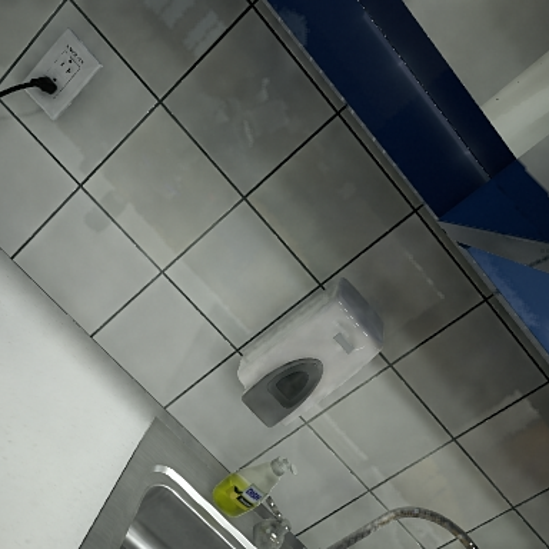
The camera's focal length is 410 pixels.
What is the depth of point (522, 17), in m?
0.570
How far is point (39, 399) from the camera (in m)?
0.609
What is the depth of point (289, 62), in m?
0.624
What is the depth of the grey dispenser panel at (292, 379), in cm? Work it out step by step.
Real size ≈ 14.2 cm
Edge pixels: (254, 413), (318, 358)
Size in the image = √((318 − 254)² + (413 − 358)²) = 84 px
Distance from the camera = focal length × real size ÷ size in the image = 410 × 14.2 ÷ 84 = 69.3 cm
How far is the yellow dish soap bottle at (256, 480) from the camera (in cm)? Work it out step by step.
Real size ≈ 15.6 cm
Edge pixels: (219, 508), (285, 459)
Size in the image = √((285 − 219)² + (508 − 459)²) = 82 px
Distance from the camera = focal length × real size ÷ size in the image = 410 × 15.6 ÷ 82 = 78.0 cm
